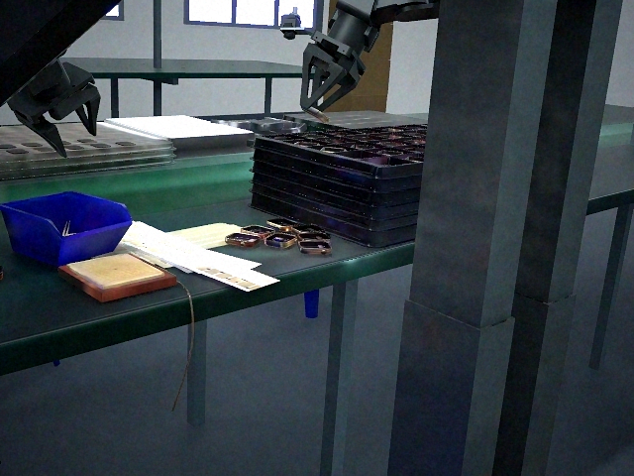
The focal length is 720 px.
From where the picture was taken, the white card sheet strip near [218, 270] is about 895 mm away.
Comparing the blue plastic bin near [41, 221] with pixel [369, 12], the nearer to the camera is the blue plastic bin near [41, 221].
Comparing pixel [283, 177] with the reddish-brown tray near [67, 276], the object at greater depth is pixel [283, 177].
For pixel [238, 303] versus pixel [331, 52], the deeper object is pixel [331, 52].
Pixel [561, 343] and the blue plastic bin near [41, 221] are 601 mm apart.
